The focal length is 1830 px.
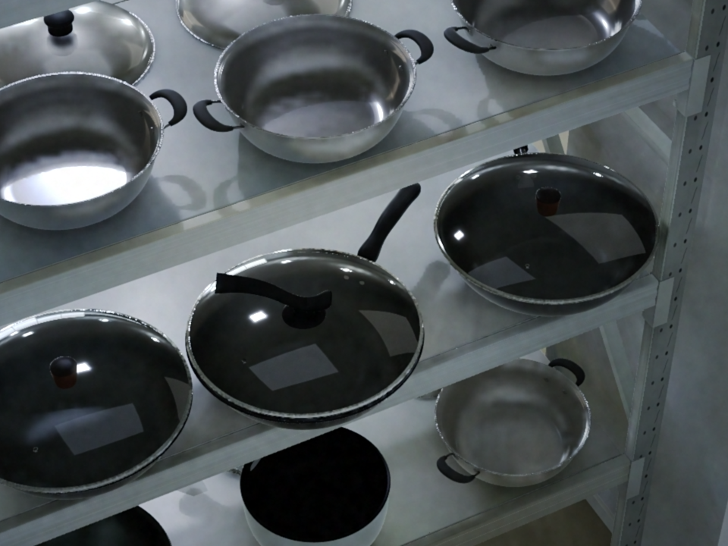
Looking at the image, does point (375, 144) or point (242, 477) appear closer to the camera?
point (375, 144)

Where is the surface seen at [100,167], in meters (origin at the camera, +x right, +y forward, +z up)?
(-0.332, 2.294, 0.132)

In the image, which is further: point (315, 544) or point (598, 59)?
point (315, 544)

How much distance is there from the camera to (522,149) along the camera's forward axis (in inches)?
111.27

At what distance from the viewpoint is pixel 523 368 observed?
3.093 m

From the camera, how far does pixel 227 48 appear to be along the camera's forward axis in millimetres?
2349

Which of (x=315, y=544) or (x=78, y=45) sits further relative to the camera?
(x=315, y=544)

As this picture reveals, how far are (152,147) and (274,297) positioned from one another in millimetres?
317

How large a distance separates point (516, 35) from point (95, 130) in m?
0.589

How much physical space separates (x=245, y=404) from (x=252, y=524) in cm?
44.6

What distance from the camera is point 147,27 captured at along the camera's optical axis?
2.505 metres

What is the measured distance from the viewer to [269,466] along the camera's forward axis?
294.1 cm

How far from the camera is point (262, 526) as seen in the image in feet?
9.176

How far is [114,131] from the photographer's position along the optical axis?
2.328 m

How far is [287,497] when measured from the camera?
9.613 feet

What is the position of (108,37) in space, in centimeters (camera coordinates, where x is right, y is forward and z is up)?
(-34.2, 243.8, 31.5)

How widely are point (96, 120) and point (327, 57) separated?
1.049 ft
